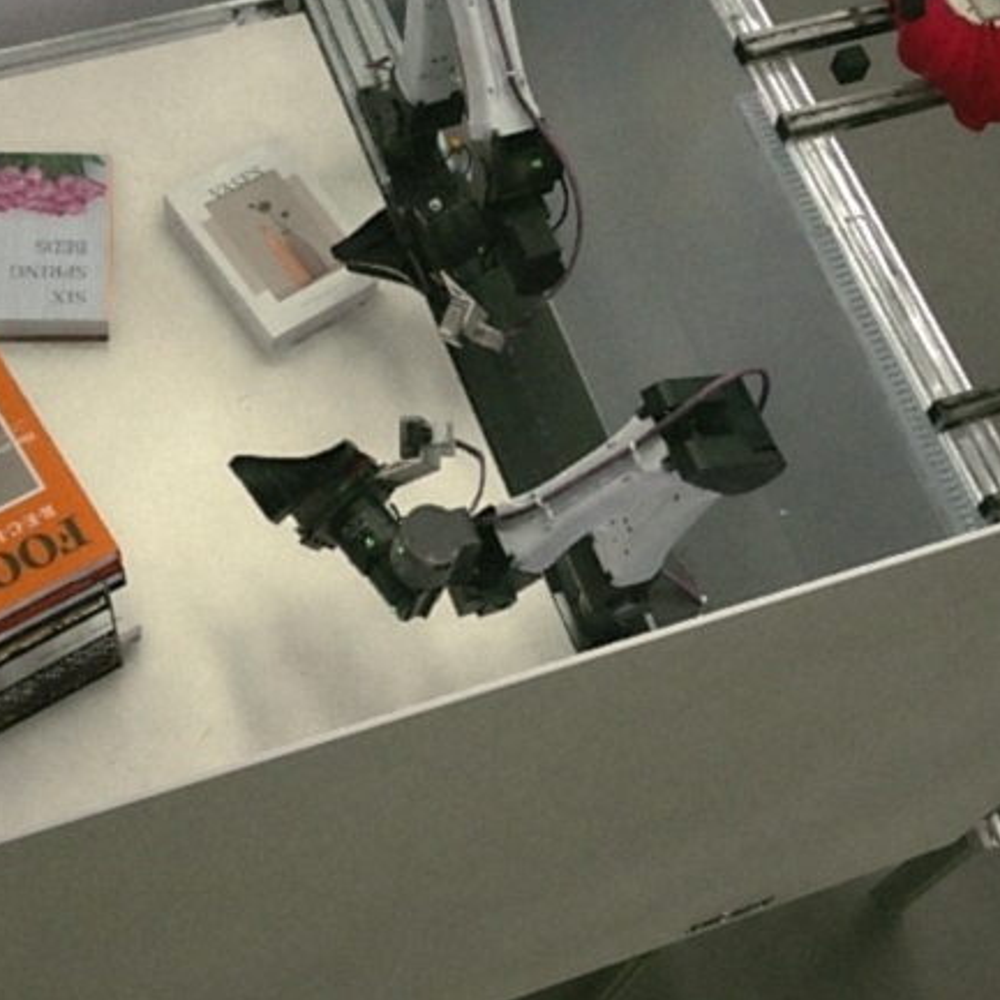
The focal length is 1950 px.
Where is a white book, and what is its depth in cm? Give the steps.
Position in the image: (280, 245)
Edges: (217, 166), (334, 322)
Size in pixels = √((334 − 217)² + (322 − 166)²) = 195 px
Physical size ≈ 22.5 cm
Distance = focal length × physical size / size in pixels = 1950 × 22.5 / 195 = 225.0 cm
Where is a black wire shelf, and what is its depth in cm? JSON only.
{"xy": [28, 710], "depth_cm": 190.9}
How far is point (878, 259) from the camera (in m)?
2.289
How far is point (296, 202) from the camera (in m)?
2.184
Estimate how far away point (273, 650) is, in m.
1.979
